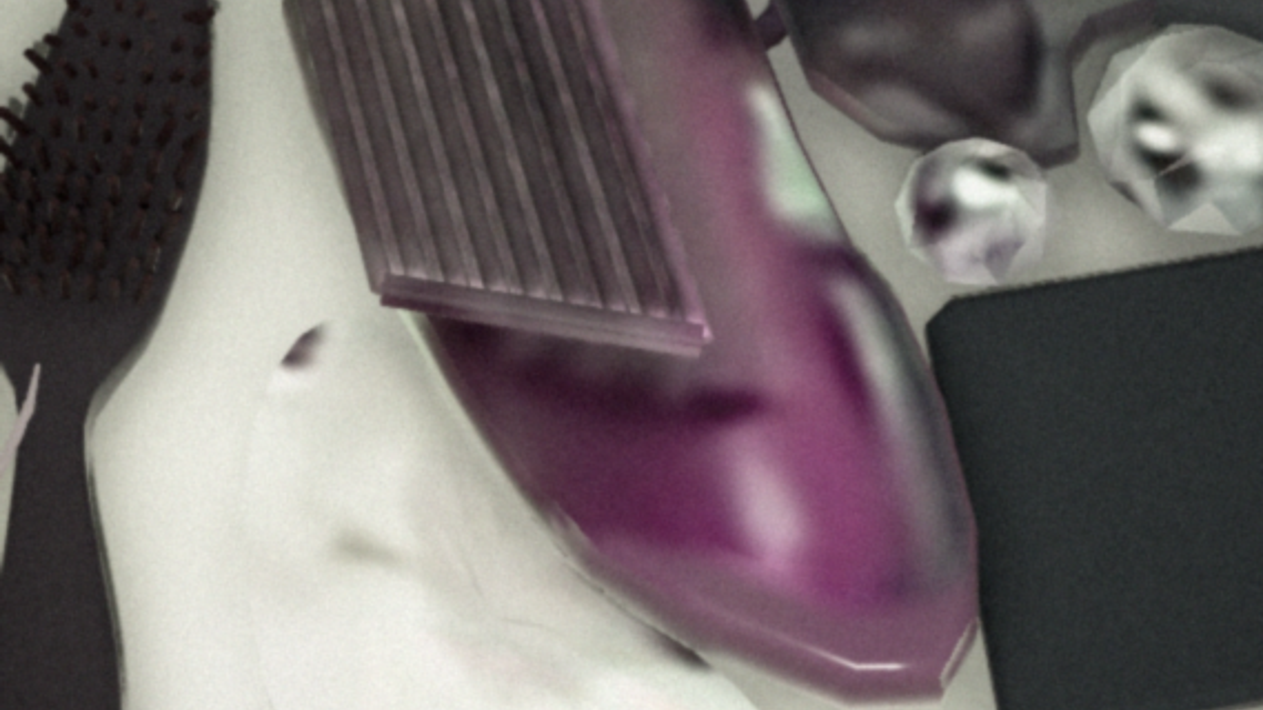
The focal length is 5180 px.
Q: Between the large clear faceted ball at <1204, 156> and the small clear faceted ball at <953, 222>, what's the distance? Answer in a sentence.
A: The distance is about 45 mm.
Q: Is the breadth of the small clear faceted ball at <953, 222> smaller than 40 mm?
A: yes
